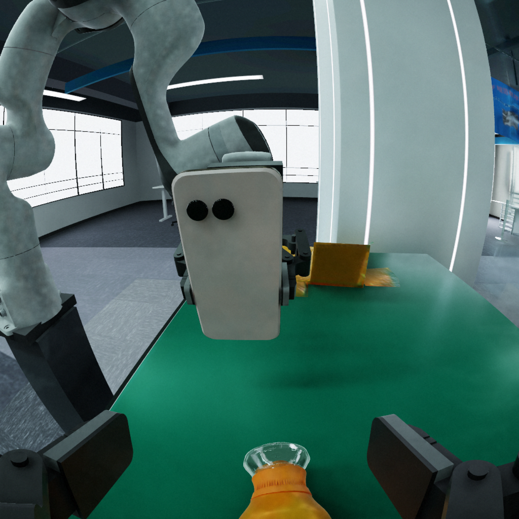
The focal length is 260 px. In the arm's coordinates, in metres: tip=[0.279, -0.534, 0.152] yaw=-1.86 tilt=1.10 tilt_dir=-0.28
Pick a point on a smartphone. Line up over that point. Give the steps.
Smartphone: pixel (234, 287)
Where the gripper would land: (255, 517)
Error right in the image ~ -0.016 m
Error up in the image ~ 0.138 m
Image right, in the arm's axes = (cos(yaw), sin(yaw)) = (cos(-1.86), sin(-1.86)) = (-0.285, -0.958)
Image up, in the arm's axes = (-sin(yaw), cos(yaw)) = (0.958, -0.285)
Move = error right * image right + error up * image up = -0.016 * (-0.285, -0.958) + 0.138 * (0.958, -0.285) = (0.137, -0.024) m
Target = tip + move = (0.279, -0.534) + (0.137, -0.024) = (0.416, -0.558) m
Length of the move = sqrt(0.137**2 + (-0.024)**2) = 0.139 m
Already lined up (within 0.02 m)? 0.139 >= 0.02, so no
